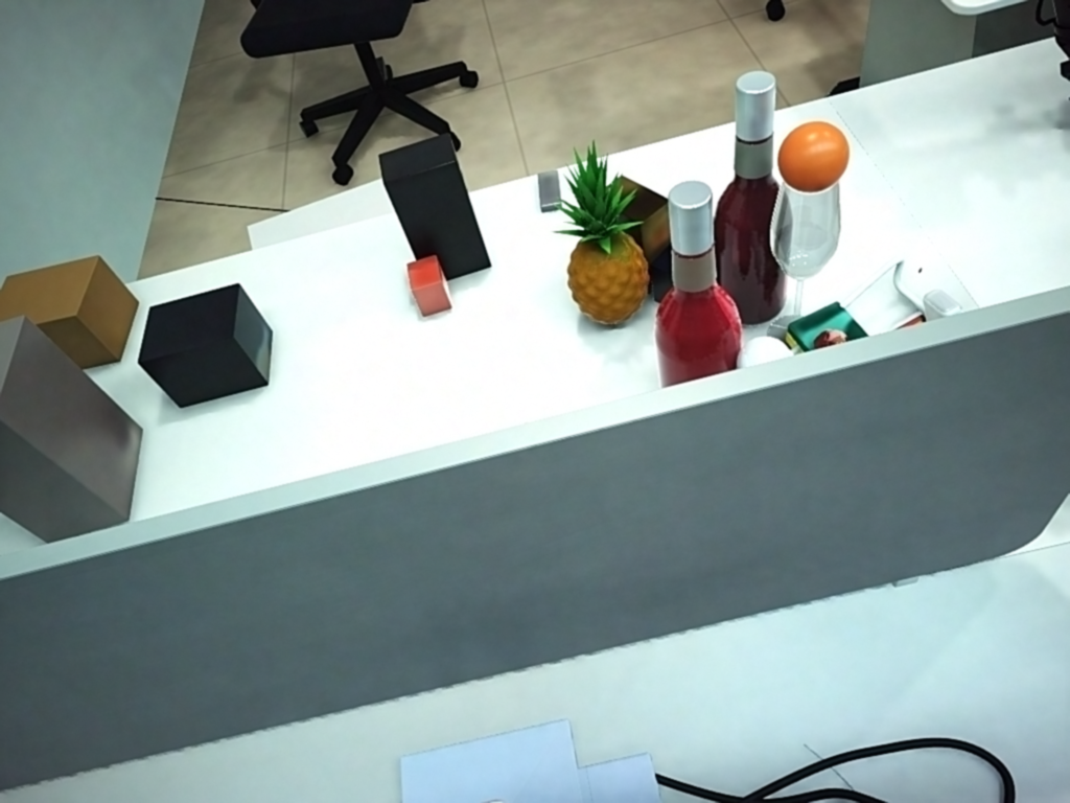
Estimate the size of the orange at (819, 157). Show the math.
Physical size ≈ 5.8 cm
Endpoints: (777, 157), (849, 157)
Size in the image = 849 - 777 = 72 px
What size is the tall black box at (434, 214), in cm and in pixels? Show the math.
Physical size ≈ 17.7 cm
Endpoints: (411, 144), (455, 278)
Size in the image = √((455 - 411)² + (278 - 144)²) = 141 px
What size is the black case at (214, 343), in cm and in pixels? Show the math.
Physical size ≈ 16.7 cm
Endpoints: (139, 364), (271, 329)
Size in the image = √((271 - 139)² + (364 - 329)²) = 137 px
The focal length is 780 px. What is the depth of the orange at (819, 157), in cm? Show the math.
Depth = focal length × physical size / size in the image = 780 × 5.8 / 72 = 62.8 cm
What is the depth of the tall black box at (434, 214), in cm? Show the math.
Depth = focal length × physical size / size in the image = 780 × 17.7 / 141 = 97.9 cm
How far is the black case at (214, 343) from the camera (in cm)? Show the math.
Depth = focal length × physical size / size in the image = 780 × 16.7 / 137 = 95.1 cm
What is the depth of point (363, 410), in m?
0.921
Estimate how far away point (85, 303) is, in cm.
101.1
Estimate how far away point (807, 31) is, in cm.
253.6
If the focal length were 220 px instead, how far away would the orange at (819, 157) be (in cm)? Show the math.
Depth = focal length × physical size / size in the image = 220 × 5.8 / 72 = 17.7 cm
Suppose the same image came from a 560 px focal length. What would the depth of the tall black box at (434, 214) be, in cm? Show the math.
Depth = focal length × physical size / size in the image = 560 × 17.7 / 141 = 70.3 cm
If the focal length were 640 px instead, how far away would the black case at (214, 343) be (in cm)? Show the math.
Depth = focal length × physical size / size in the image = 640 × 16.7 / 137 = 78.0 cm
